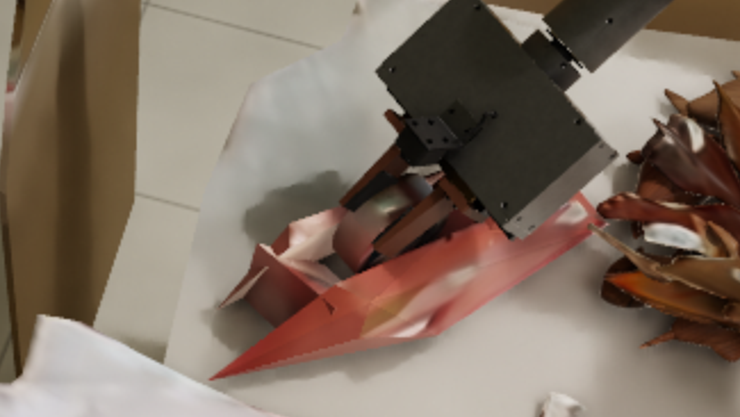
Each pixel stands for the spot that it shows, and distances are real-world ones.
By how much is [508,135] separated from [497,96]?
0.027 metres

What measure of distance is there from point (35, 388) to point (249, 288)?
0.532 feet

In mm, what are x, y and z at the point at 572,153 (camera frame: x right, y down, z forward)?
(125, -34, 973)

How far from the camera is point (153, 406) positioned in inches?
40.81

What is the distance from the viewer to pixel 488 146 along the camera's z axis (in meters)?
0.996

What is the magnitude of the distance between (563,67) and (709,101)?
0.282m

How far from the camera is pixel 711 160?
1174mm

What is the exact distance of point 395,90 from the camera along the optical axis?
103.1cm

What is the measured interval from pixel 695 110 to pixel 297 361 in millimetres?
393

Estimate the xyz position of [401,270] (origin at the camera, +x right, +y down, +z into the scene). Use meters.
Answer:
(0.021, 0.041, 1.047)

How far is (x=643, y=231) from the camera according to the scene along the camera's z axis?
45.56 inches

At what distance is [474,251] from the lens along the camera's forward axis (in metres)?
1.092

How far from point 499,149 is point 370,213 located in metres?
0.105

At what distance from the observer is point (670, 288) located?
3.714 ft

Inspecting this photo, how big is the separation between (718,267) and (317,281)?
0.963 ft

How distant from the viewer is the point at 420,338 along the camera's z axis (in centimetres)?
110.1

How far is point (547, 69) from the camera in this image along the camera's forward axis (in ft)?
3.266

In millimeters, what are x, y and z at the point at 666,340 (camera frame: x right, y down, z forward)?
(211, 94, 1124)
